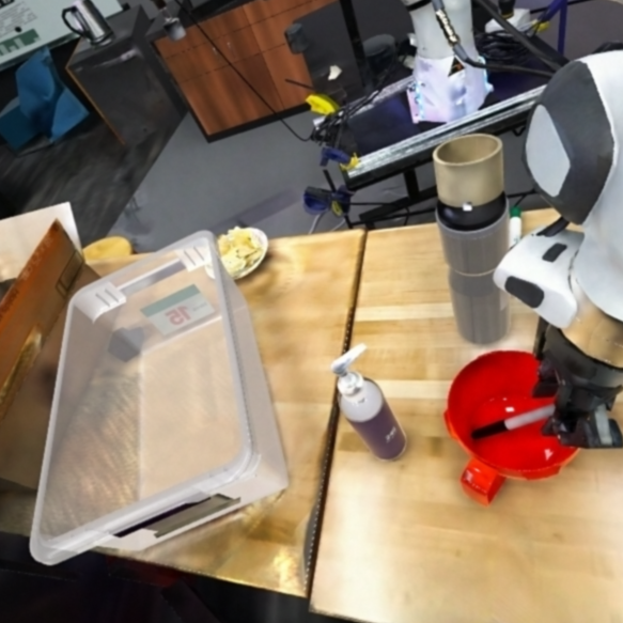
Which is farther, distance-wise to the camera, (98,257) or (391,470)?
(98,257)

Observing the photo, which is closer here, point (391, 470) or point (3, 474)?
point (391, 470)

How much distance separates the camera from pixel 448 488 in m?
0.51

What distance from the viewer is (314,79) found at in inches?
54.00

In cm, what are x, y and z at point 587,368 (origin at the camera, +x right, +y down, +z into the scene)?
(20.4, 4.2, 32.1)

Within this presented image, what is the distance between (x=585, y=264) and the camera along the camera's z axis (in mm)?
278

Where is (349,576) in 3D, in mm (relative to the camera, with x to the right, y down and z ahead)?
(44, 297, 499)

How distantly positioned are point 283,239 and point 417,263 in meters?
0.29

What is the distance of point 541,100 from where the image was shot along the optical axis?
0.28 m

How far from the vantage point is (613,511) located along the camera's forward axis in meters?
0.45

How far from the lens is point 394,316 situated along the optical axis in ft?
2.24

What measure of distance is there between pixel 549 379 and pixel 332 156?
0.69 metres

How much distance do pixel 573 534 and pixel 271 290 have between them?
1.865 feet

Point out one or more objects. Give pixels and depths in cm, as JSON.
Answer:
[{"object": "purple pump bottle", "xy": [379, 440], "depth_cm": 50.0}, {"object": "clear plastic box", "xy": [169, 427], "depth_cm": 71.2}, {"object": "grey bottle", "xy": [471, 317], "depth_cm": 54.8}]

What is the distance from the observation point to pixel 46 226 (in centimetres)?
87.8

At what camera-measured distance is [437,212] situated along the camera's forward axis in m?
0.45

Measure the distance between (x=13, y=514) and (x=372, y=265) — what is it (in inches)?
28.02
